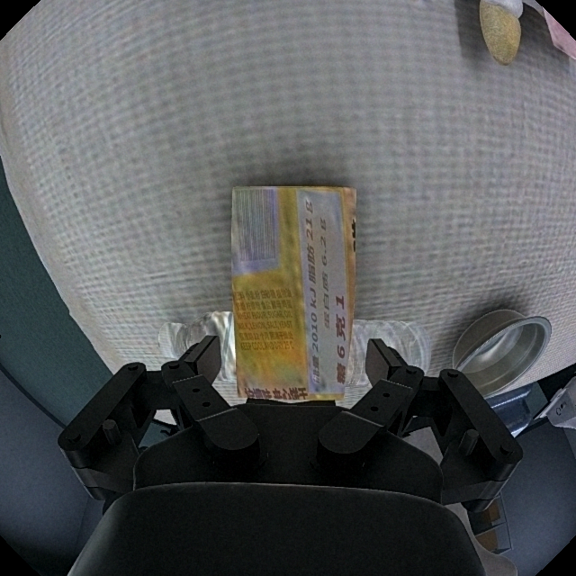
**The yellow box at 299,309: less than 24 centimetres from camera? (Y/N)**
Y

**Camera distance of the spot at 181,63?**
Approximately 10.9 centimetres

**What is the Euclidean distance between the steel bowl at 502,343 and the spot at 84,319?**
Approximately 50.0 centimetres

**What's the distance to the steel bowl at 502,343 from the camera position?**
Approximately 23.5 centimetres

**Is the spot at 450,396 more than 5.7 centimetres from where the picture was taken? (Y/N)**
Y

**Identify the one closer to the camera: the spot at 320,237 or the spot at 84,319.**
The spot at 320,237

**please estimate depth for the spot at 300,349**
Approximately 15.3 centimetres

**How far do you reckon the spot at 450,396 is from the yellow box at 299,309?**
Approximately 9.3 centimetres

